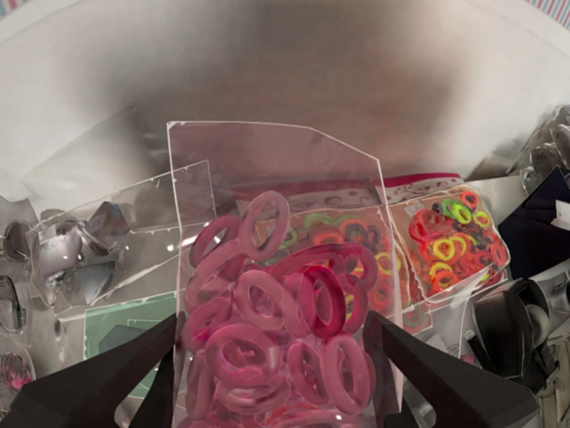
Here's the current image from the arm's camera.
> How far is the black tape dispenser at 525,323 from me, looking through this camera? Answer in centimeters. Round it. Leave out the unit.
14
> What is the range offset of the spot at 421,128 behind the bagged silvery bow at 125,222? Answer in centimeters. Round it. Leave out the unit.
7
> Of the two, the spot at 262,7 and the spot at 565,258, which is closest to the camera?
spot at 262,7
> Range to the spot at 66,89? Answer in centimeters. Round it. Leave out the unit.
11
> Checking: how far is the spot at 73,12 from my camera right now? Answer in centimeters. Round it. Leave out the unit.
8
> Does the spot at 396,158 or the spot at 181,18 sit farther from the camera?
spot at 396,158
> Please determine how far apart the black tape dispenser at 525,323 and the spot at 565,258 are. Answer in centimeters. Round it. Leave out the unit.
7
